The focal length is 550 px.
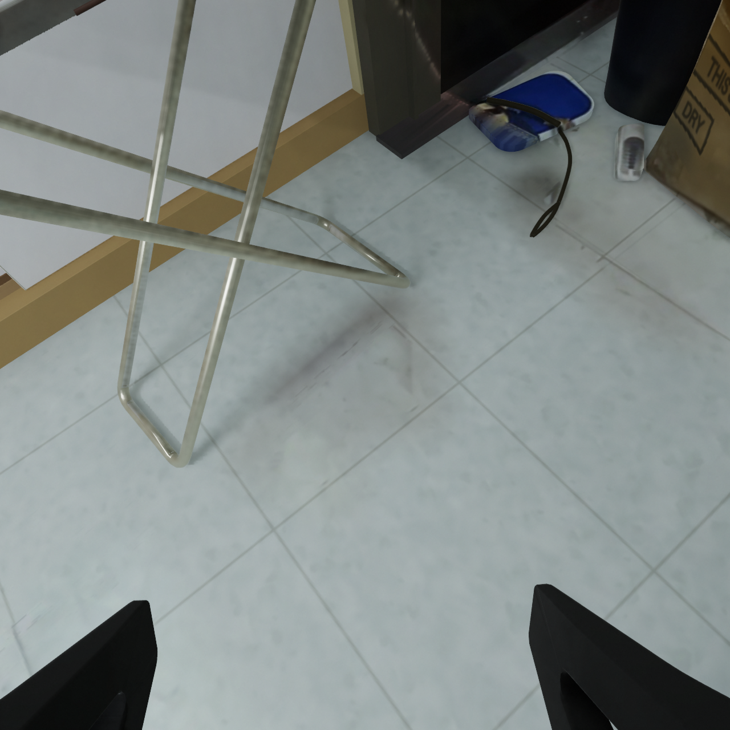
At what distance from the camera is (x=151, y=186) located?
74.6cm

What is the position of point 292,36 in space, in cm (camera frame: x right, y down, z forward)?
(-7.1, -32.4, 54.0)

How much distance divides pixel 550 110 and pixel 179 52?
0.811 m

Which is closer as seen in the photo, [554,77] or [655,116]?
[655,116]

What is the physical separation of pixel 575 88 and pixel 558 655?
1.337 metres

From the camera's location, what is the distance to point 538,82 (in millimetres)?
1208

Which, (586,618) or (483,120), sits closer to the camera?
(586,618)

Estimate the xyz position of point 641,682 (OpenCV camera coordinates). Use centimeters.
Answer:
(3.5, 4.0, 6.9)

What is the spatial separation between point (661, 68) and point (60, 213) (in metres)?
1.088

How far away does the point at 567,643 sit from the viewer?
0.291 ft

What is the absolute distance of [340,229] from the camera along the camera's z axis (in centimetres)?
106.7

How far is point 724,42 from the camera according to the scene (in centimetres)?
77.6

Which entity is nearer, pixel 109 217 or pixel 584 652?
pixel 584 652

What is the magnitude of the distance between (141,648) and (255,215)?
0.597m

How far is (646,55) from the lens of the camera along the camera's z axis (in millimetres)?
1035

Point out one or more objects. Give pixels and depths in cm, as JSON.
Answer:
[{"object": "blue rounded slab", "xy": [563, 103], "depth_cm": 116.6}]

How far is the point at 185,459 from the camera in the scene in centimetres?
84.9

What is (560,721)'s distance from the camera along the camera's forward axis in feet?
0.304
